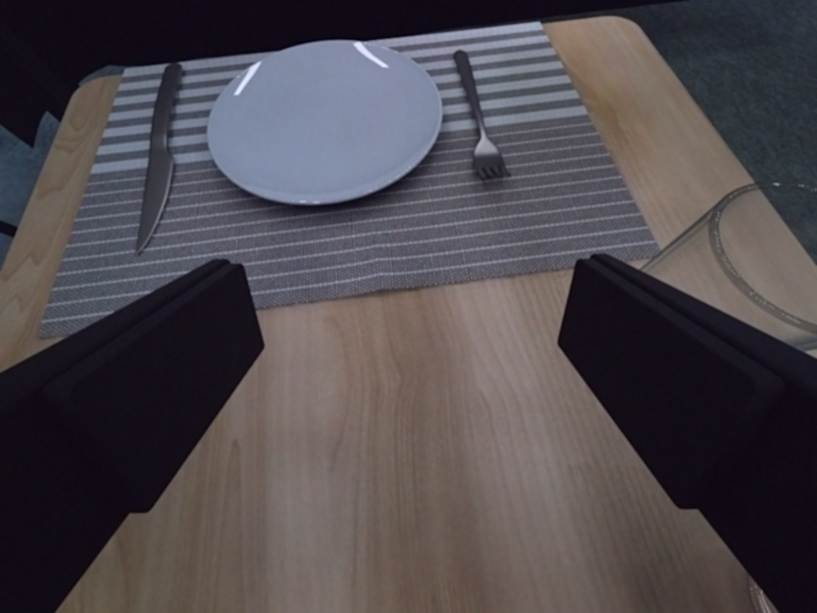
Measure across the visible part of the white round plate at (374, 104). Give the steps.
Physical size: about 20.2 cm
Opposite edges: (207, 142), (442, 103)
Apparent size = sqrt((442 - 207)^2 + (142 - 103)^2) = 238 px
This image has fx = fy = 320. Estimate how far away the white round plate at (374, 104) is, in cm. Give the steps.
Distance = focal length * physical size / apparent size = 320 * 20.2 / 238 = 27.2 cm
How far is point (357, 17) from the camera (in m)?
0.971
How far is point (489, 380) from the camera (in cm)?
20.6
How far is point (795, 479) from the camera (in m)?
0.033
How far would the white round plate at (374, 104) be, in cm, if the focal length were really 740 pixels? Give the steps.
Distance = focal length * physical size / apparent size = 740 * 20.2 / 238 = 62.8 cm
